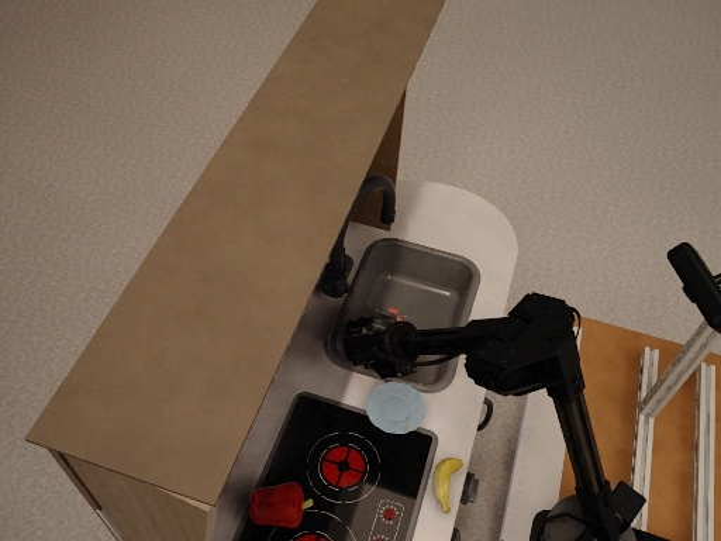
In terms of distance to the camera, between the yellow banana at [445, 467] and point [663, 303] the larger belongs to point [663, 303].
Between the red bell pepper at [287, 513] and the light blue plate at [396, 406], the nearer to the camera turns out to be the red bell pepper.
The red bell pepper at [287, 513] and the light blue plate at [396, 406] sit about 21 cm from each other.
